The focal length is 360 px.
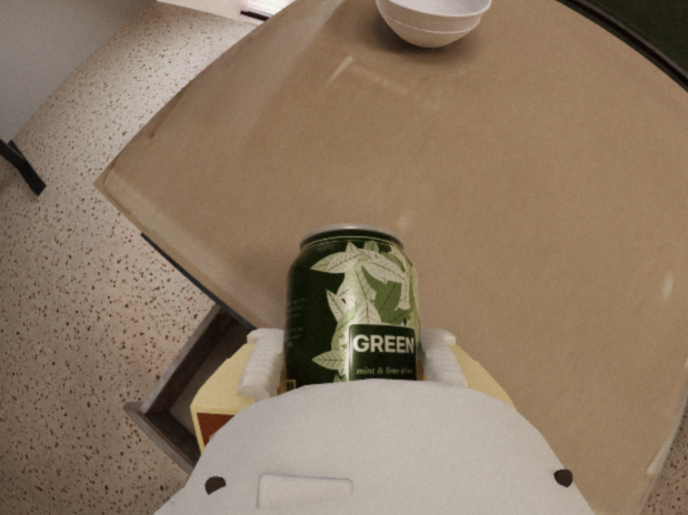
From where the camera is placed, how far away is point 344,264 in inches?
5.91

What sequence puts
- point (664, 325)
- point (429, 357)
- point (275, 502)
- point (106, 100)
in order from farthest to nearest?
point (106, 100)
point (664, 325)
point (429, 357)
point (275, 502)

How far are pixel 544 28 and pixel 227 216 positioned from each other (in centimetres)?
45.5

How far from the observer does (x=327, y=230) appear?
16.5cm

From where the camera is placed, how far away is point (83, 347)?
3.523ft

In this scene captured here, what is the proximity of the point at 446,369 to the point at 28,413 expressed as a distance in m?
1.701

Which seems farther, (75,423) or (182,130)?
(75,423)

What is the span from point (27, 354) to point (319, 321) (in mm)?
1647

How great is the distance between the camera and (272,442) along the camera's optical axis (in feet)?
0.155

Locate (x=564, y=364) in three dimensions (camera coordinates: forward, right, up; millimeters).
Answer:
(228, 166, -81)

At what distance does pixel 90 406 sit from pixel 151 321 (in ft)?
1.392

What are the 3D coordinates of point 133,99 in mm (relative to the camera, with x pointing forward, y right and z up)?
(1457, -1039, 784)

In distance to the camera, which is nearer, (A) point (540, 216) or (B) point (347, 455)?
(B) point (347, 455)

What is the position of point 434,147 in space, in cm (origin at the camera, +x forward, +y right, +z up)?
(29.0, 7.6, 9.4)

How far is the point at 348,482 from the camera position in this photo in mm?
38

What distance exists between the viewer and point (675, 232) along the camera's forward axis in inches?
10.27

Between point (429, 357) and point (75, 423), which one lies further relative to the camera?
point (75, 423)

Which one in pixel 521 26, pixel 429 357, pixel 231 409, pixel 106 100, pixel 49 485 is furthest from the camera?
pixel 106 100

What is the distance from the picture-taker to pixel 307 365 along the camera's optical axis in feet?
0.463

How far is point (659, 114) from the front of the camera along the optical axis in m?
0.314

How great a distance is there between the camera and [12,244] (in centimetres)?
122.5

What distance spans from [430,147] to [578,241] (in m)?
0.151

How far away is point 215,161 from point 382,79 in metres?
0.175
